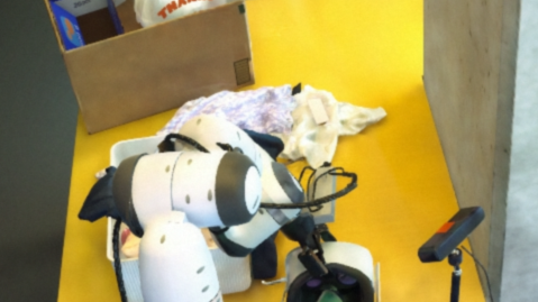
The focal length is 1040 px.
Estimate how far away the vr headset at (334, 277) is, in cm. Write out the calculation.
Actual span ≈ 18.7 cm
Edges: (286, 280), (379, 275)
Apparent span = √((379 - 286)² + (280 - 275)²) = 93 px
Distance = focal length · actual span / apparent span = 1040 · 18.7 / 93 = 209.1 cm
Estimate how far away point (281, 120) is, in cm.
258.1
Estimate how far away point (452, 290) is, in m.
1.872
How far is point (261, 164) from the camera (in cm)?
164.1
